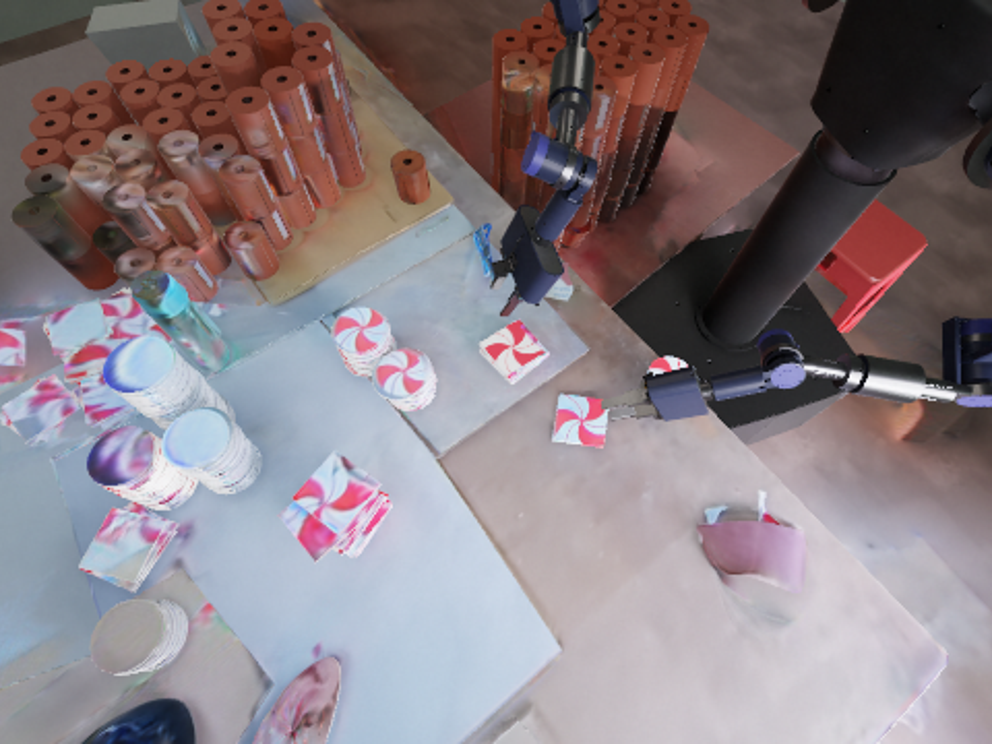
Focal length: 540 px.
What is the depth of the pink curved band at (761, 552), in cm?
92.0
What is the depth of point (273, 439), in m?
1.026
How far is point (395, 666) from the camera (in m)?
0.864
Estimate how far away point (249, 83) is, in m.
1.081
